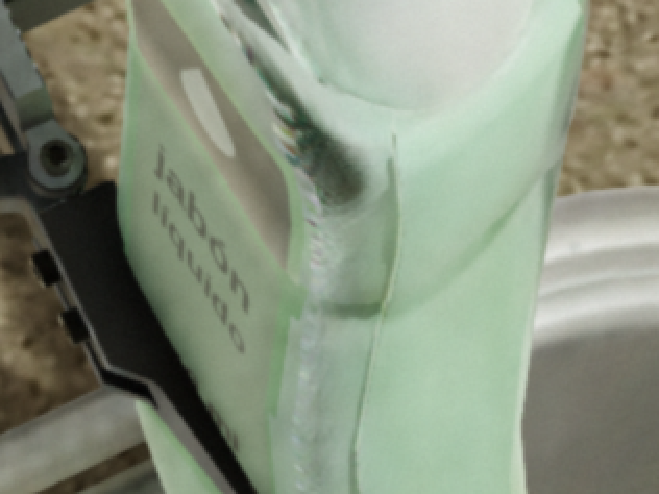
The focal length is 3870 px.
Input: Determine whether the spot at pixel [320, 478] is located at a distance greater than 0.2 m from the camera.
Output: yep
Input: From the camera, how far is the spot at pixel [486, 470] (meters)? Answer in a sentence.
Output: The depth of the spot at pixel [486, 470] is 0.576 m.
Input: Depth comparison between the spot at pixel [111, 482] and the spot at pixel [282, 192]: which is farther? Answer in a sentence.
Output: Between the spot at pixel [111, 482] and the spot at pixel [282, 192], the object deeper in the scene is the spot at pixel [111, 482].
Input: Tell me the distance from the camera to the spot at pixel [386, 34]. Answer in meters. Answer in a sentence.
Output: Relative to the camera, the spot at pixel [386, 34] sits at a depth of 0.441 m.
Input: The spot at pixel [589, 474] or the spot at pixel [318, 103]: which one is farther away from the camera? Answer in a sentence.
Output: When the spot at pixel [589, 474] and the spot at pixel [318, 103] are compared by camera distance, the farther is the spot at pixel [589, 474].
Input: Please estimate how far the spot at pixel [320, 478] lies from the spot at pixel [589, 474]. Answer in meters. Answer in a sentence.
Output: The Euclidean distance from the spot at pixel [320, 478] to the spot at pixel [589, 474] measures 0.246 m.
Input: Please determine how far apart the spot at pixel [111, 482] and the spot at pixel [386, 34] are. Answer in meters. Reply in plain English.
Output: Straight-line distance, the spot at pixel [111, 482] to the spot at pixel [386, 34]: 0.298 m.
